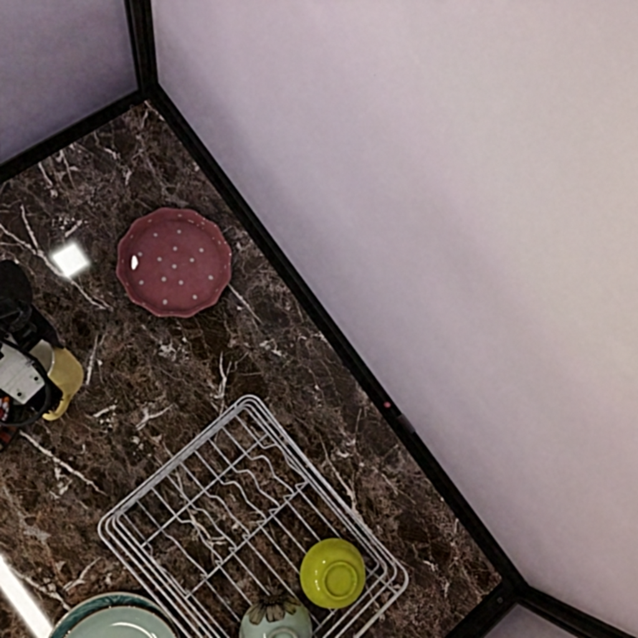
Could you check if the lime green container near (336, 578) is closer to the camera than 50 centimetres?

no

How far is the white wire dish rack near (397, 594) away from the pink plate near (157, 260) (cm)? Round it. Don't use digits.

sixty-nine centimetres

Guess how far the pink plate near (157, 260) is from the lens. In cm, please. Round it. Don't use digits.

one hundred ten centimetres

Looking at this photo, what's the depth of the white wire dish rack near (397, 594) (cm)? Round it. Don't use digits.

one hundred centimetres

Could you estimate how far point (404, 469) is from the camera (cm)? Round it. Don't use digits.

one hundred fifteen centimetres

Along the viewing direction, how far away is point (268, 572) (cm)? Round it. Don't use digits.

one hundred seven centimetres

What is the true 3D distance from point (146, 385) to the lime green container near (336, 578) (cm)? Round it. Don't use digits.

forty-five centimetres

